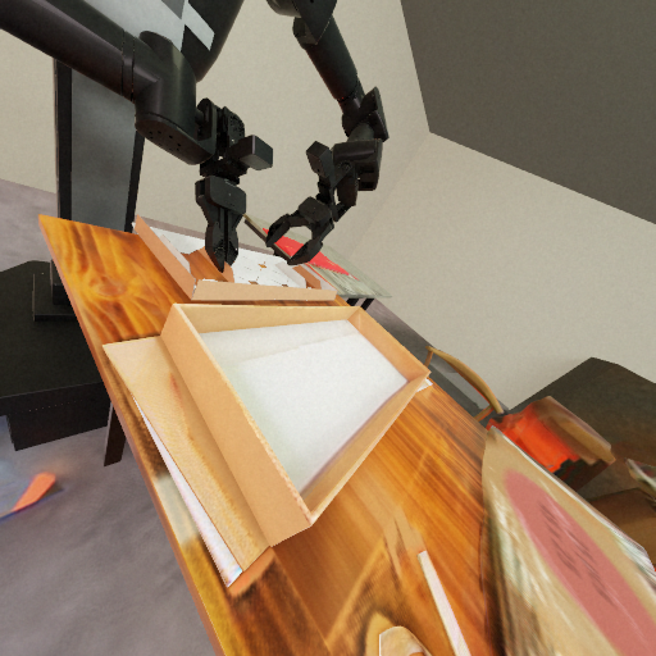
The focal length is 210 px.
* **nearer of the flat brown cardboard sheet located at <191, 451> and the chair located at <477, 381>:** flat brown cardboard sheet
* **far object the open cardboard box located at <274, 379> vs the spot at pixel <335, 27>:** spot at pixel <335, 27>
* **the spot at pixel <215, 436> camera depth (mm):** 215
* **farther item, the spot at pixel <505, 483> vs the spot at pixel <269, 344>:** spot at pixel <505, 483>
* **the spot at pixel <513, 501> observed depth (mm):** 411
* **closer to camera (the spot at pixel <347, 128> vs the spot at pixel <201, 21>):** spot at pixel <201, 21>
